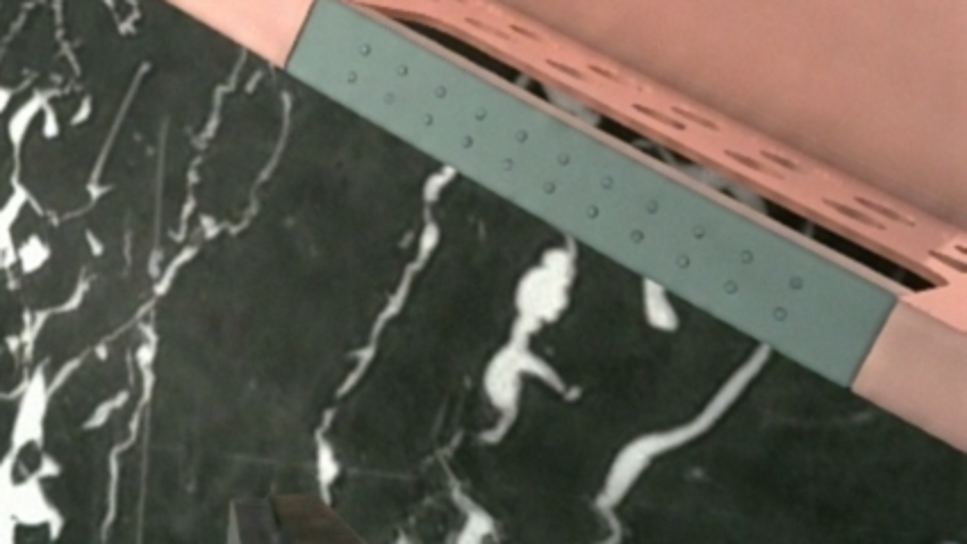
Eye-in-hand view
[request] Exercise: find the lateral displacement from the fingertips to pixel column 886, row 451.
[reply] 4.5 inches to the right.
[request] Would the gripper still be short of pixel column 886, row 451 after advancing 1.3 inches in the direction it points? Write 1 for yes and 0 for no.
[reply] 1
